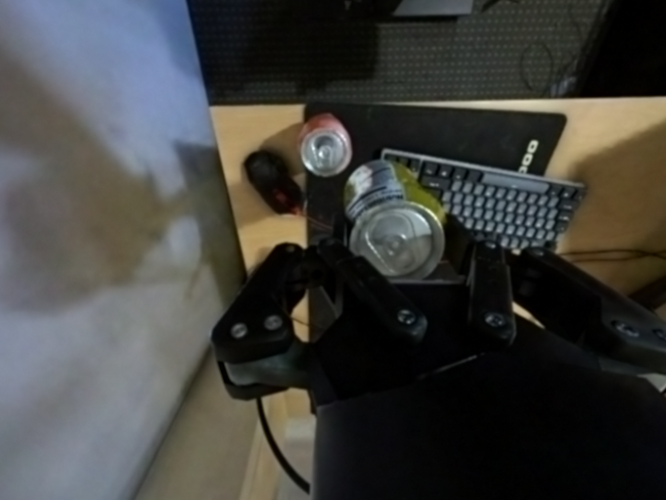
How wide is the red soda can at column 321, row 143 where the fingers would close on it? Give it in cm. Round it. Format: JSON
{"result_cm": 7}
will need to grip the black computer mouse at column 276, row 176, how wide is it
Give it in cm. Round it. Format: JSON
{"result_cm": 6}
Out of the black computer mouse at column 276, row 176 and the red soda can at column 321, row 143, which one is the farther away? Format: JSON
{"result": "black computer mouse"}
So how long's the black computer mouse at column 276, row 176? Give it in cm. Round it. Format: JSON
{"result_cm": 12}
